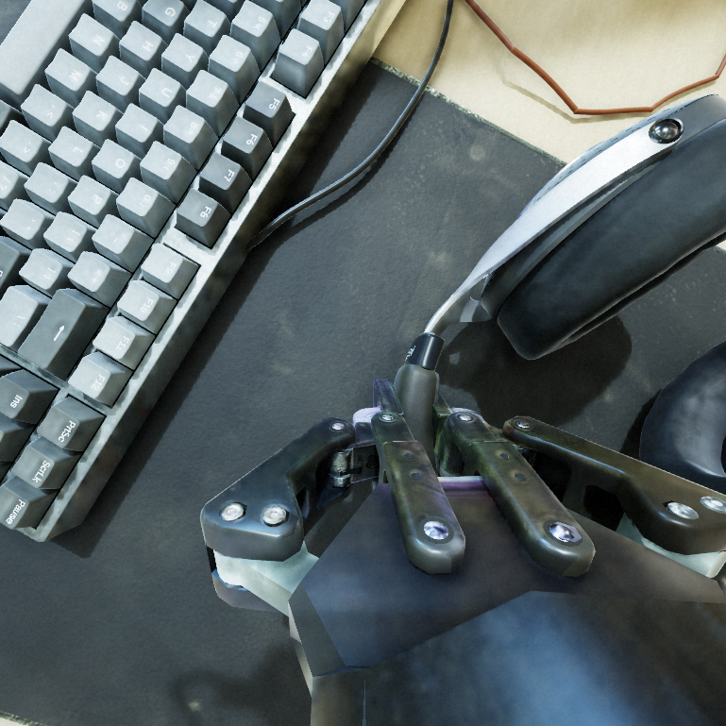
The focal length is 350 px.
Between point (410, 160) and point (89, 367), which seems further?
point (410, 160)

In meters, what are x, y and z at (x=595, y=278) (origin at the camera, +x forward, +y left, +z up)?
(0.130, -0.077, 0.027)

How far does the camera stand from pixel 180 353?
6.66 inches

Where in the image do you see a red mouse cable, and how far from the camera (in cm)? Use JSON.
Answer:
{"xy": [537, 69], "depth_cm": 22.6}

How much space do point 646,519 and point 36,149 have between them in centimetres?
25.7

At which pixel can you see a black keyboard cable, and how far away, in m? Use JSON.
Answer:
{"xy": [295, 210], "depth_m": 0.188}

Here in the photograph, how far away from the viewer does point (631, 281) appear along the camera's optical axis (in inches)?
4.93

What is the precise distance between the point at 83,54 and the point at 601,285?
238 mm

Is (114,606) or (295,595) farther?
(114,606)

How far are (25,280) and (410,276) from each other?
7.41 inches

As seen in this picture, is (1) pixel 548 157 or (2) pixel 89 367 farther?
(1) pixel 548 157

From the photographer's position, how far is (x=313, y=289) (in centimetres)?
19.6

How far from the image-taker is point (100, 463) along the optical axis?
146 mm

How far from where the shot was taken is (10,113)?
0.150 metres

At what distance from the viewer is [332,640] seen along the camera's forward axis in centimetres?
5.2

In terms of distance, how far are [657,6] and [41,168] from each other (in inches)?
14.36

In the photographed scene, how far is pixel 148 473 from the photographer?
0.554 feet

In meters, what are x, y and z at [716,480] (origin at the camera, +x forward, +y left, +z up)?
(0.159, -0.150, -0.053)

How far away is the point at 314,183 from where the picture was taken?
0.201 m

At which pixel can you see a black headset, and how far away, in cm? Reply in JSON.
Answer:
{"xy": [565, 257], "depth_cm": 13.5}
